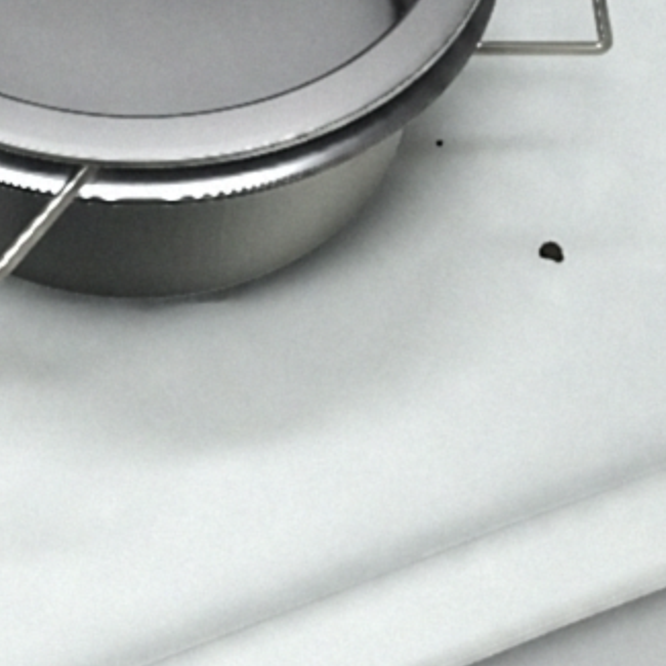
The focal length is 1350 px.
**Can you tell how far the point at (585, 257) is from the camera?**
approximately 20.7 cm

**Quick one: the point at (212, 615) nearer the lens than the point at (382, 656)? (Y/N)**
N

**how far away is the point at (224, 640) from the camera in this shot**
approximately 14.3 cm

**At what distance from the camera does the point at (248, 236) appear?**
approximately 18.3 cm

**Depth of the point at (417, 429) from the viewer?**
approximately 18.9 cm

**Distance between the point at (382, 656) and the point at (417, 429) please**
approximately 5.1 cm

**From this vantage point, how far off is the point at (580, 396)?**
approximately 19.5 cm

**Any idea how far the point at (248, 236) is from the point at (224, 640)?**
approximately 6.0 cm

